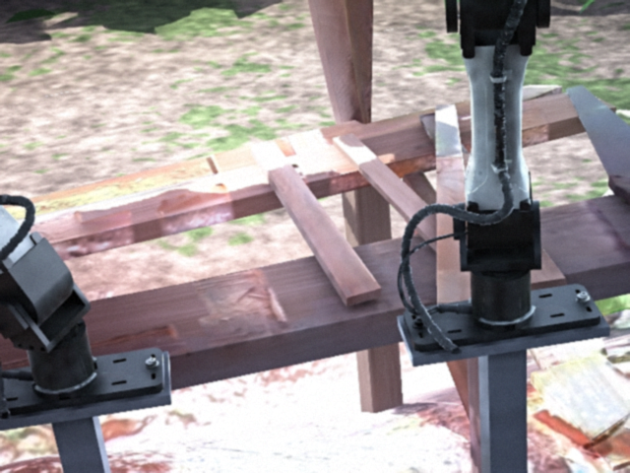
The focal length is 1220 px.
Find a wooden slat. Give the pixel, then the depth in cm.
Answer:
(305, 211), 163.7 cm

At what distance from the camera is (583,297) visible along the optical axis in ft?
4.216

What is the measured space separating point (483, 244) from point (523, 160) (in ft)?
0.330

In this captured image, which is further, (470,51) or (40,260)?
(40,260)

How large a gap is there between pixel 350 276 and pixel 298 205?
210 millimetres

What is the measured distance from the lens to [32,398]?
4.029 feet

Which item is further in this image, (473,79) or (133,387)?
(133,387)

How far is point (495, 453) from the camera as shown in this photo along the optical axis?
1.348 metres

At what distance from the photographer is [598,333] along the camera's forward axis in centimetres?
126.6

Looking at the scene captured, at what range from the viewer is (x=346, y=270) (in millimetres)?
1489

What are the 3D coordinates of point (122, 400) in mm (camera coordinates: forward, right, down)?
(1228, -194, 166)

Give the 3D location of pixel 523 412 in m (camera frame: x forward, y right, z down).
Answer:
(1.326, 0.227, 0.192)

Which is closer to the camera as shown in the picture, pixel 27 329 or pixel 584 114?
pixel 27 329

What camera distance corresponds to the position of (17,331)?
1.173 meters

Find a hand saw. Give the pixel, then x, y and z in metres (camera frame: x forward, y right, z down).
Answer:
[597,115], at (1.863, 0.432, -0.185)

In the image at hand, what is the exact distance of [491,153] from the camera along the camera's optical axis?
3.815ft

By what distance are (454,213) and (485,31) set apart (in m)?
0.186

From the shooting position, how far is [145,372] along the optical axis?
1.249 metres

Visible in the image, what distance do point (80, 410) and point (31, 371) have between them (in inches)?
2.74
